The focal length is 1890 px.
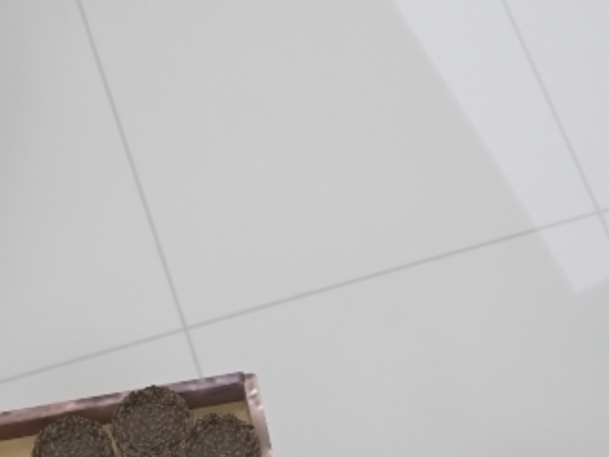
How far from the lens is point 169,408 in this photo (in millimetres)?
1683

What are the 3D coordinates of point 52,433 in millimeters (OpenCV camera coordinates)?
(-224, 182, 1670)

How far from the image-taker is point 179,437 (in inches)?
65.66

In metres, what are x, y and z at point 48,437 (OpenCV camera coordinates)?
(-0.227, 0.185, 1.668)

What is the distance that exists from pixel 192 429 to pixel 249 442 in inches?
2.05

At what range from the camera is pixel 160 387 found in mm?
1690

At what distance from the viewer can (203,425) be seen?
1674 mm

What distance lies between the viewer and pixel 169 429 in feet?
5.48

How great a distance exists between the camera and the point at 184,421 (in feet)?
5.49

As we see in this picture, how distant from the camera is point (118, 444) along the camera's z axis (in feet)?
5.47

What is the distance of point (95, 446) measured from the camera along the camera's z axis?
65.49 inches

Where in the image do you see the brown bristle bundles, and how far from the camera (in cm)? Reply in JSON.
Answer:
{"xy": [139, 425], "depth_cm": 167.3}

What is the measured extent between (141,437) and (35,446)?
9.4cm
